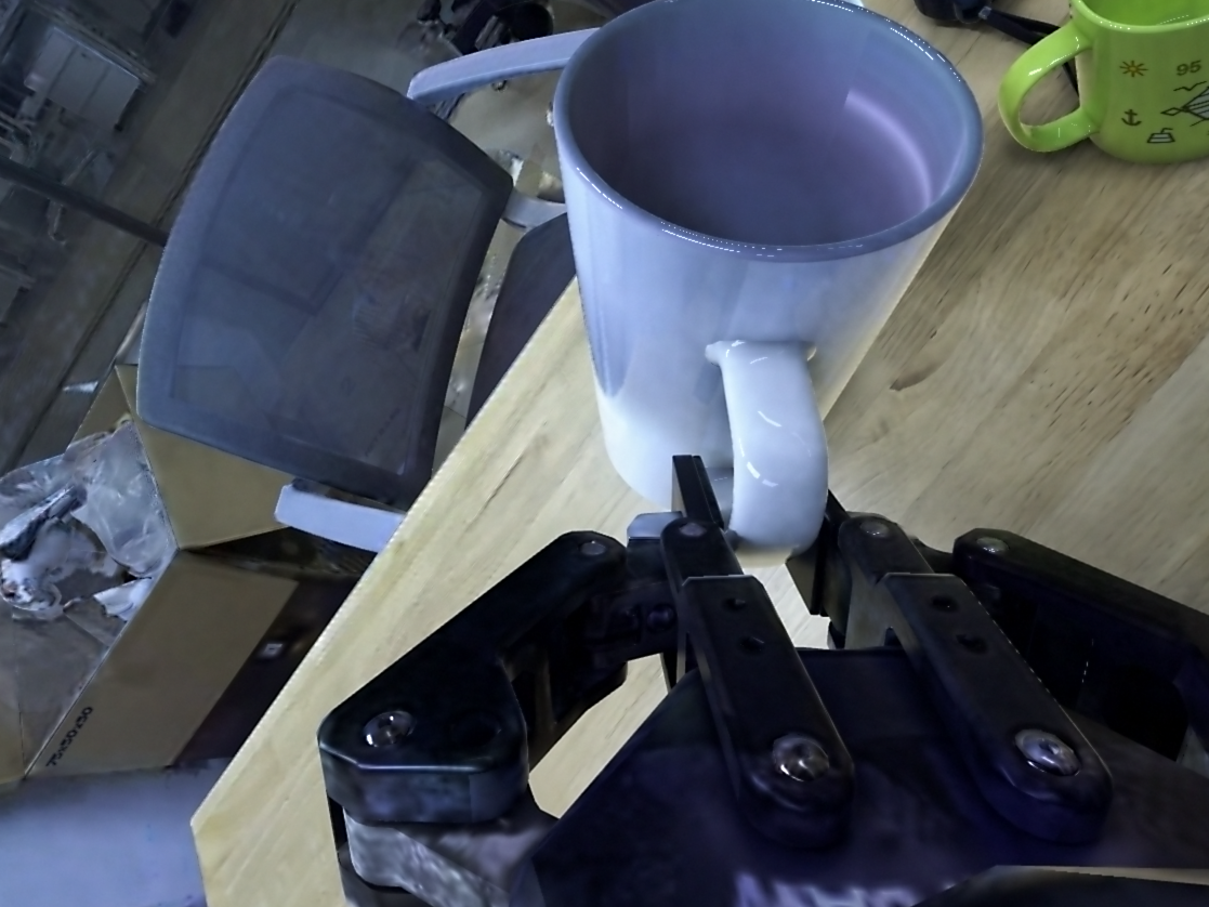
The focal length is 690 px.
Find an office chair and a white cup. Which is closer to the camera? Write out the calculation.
Office chair: at (324, 327), depth ≈ 79.9 cm
White cup: at (849, 141), depth ≈ 17.2 cm
Compare the depths: 17.2 < 79.9
Closer: white cup
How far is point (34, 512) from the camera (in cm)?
146.2
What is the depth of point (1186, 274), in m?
0.326
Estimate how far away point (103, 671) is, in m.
1.253
